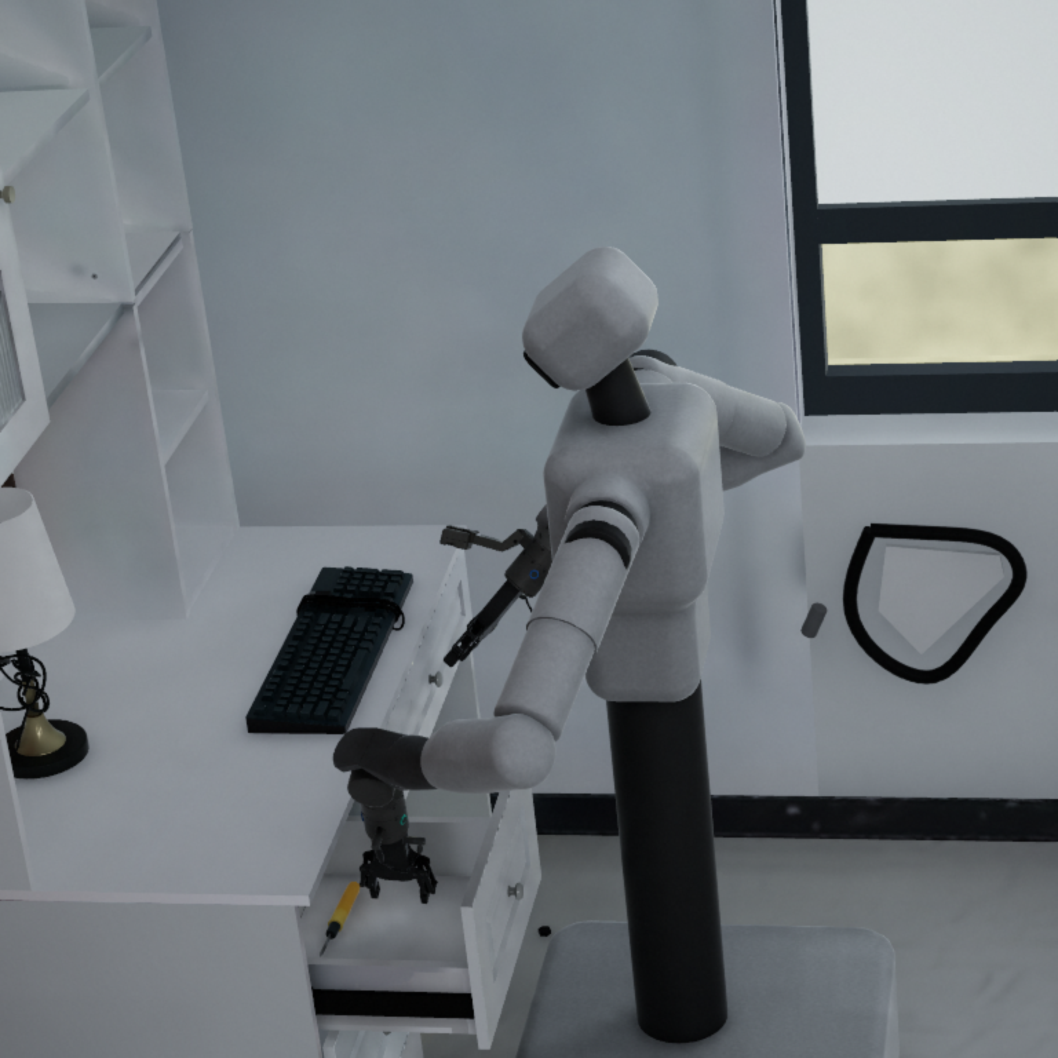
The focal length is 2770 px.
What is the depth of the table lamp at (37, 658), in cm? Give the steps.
Real size ≈ 39.1 cm
Opposite edges: (20, 489), (49, 775)
Size in pixels = √((49 - 20)² + (775 - 489)²) = 287 px
Depth = focal length × real size / size in pixels = 2770 × 39.1 / 287 = 377.4 cm
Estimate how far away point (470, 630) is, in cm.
402.6
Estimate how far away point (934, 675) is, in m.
4.589
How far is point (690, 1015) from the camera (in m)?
3.876
